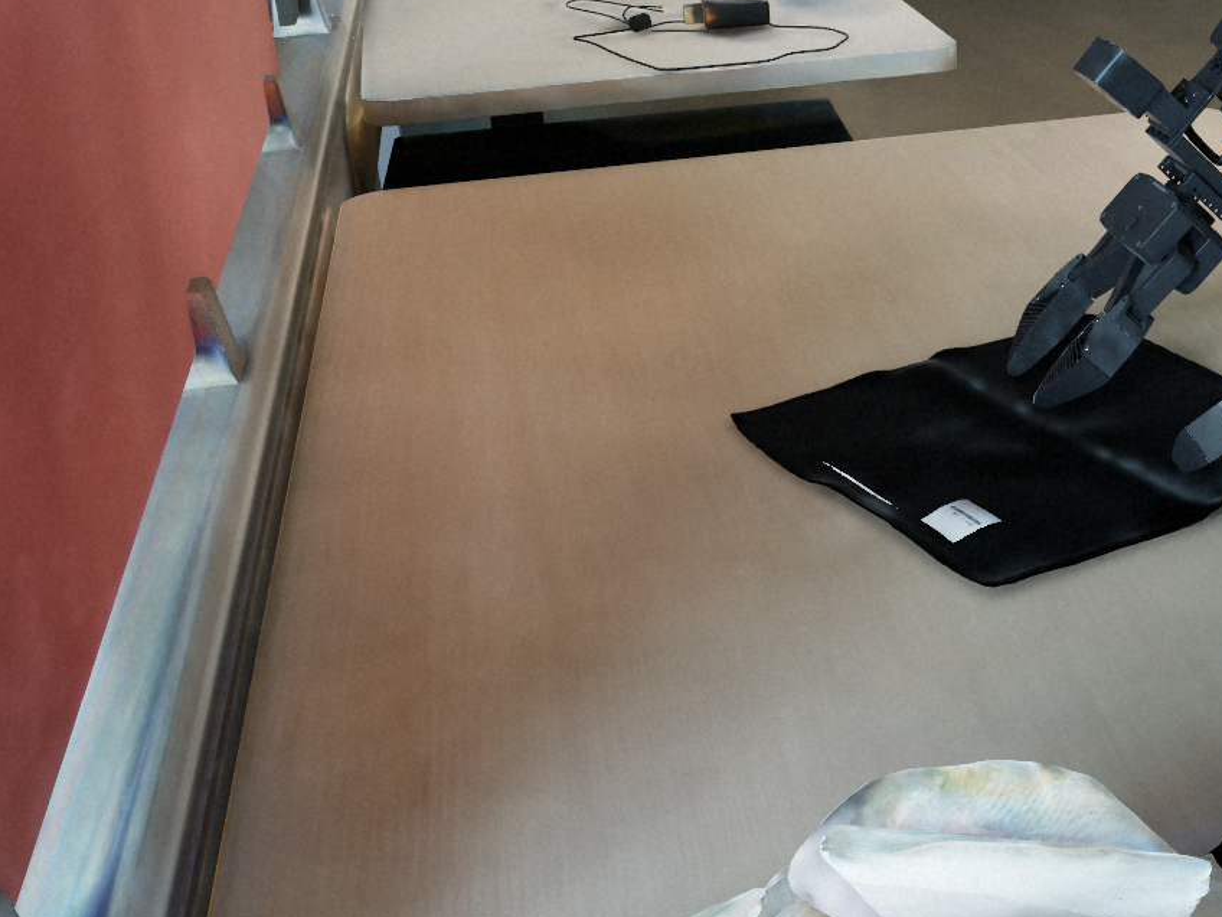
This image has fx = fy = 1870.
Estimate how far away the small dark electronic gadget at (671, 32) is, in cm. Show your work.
Physical span ≈ 31.8 cm
Endpoints: (573, 37), (821, 26)
Span in the image = √((821 - 573)² + (37 - 26)²) = 248 px
Depth = focal length × physical span / span in the image = 1870 × 31.8 / 248 = 239.8 cm
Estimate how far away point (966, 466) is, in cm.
121.9
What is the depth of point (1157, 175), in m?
1.787
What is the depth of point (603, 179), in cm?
186.3
